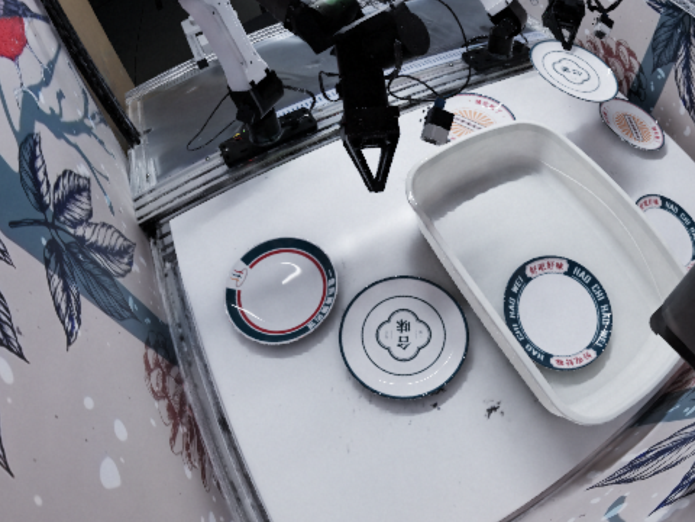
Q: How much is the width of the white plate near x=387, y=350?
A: Maybe 17.8 centimetres.
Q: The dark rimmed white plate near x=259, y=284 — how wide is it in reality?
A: That'd be about 18.0 centimetres.
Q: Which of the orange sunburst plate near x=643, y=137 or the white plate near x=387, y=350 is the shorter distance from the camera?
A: The white plate, it seems.
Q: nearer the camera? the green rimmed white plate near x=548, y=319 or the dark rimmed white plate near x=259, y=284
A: Closer: the green rimmed white plate
